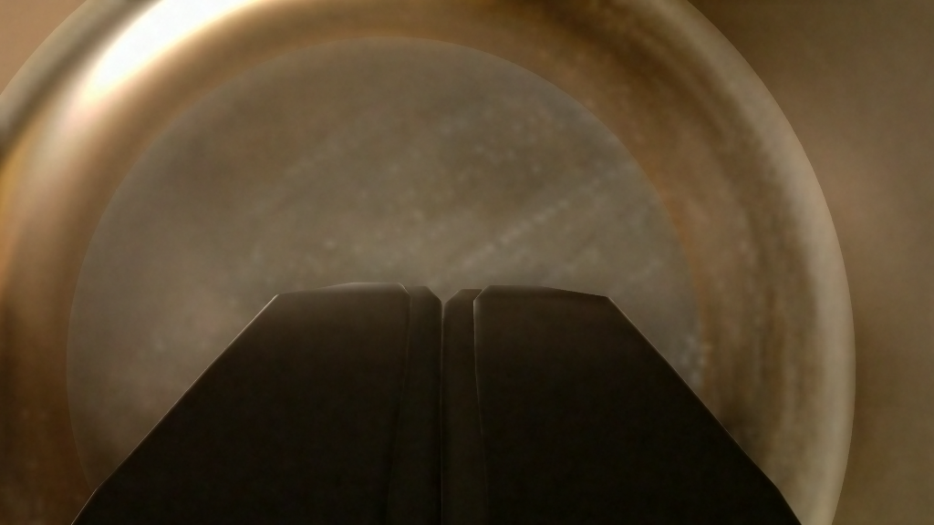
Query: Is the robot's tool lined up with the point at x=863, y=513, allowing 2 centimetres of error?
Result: No.
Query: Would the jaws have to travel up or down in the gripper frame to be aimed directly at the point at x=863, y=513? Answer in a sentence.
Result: It's down in the gripper's frame.
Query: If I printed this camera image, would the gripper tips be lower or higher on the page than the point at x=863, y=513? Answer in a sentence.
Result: In the camera image, the gripper tips appear higher than the point at x=863, y=513.
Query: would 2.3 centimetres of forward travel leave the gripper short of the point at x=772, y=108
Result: Yes.
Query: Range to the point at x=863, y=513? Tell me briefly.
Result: 9.6 centimetres.
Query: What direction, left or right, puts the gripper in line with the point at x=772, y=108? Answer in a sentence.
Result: It's right for the point at x=772, y=108.
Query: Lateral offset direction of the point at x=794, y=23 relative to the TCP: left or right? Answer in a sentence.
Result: I'm going with right.
